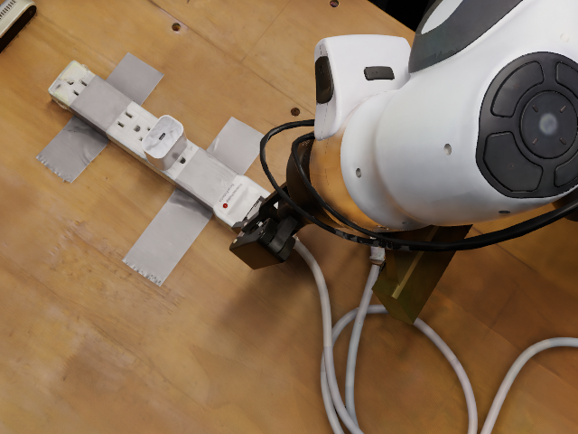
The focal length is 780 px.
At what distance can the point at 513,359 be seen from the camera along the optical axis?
0.76 metres

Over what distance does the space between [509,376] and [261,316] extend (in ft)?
0.81

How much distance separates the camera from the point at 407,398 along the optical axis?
0.75 meters

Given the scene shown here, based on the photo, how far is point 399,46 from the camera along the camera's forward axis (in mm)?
514

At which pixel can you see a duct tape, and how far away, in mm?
(147, 253), 776 mm

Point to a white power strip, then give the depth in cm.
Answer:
(131, 127), 77.7 cm

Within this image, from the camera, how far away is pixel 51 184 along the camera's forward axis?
0.79m

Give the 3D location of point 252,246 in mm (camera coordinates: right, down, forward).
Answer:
(-27, 22, 575)

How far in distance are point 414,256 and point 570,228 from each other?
0.33 meters

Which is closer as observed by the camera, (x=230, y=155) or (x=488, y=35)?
(x=488, y=35)

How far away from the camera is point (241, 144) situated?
80.4 cm

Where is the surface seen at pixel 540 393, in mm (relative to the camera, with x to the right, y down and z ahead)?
(245, 172, 758)

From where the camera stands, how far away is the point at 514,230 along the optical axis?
1.486 ft

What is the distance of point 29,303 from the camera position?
2.504 ft

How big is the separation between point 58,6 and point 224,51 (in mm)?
186

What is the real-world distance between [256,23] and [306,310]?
0.31 metres

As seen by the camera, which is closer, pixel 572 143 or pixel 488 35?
pixel 572 143

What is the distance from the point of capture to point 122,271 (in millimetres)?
773

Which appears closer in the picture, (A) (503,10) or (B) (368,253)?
(A) (503,10)
